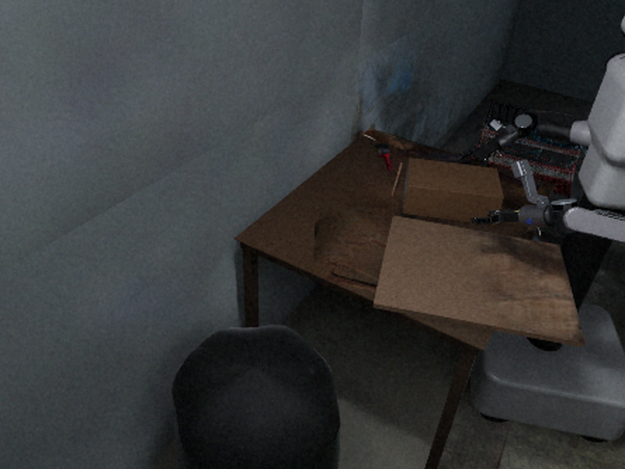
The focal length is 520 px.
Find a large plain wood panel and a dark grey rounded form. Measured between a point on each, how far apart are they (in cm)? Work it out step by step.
Large plain wood panel: at (483, 296), depth ≈ 141.8 cm
Dark grey rounded form: at (273, 400), depth ≈ 129.0 cm
Offset across the image ≈ 61.8 cm
Depth offset = 141.8 − 129.0 = 12.8 cm
Total distance = √(offset across the image² + depth offset²) = √(61.8² + 12.8²) = 63.1 cm
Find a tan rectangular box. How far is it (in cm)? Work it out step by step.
Location: (471, 187)
Edge pixels: (404, 185), (504, 197)
Span in pixels = √((504 − 404)² + (197 − 185)²) = 101 px
True span ≈ 31.8 cm
Depth = focal length × true span ÷ span in pixels = 520 × 31.8 ÷ 101 = 163.7 cm
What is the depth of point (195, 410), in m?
1.285
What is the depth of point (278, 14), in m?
1.484
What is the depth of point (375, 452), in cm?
177.5
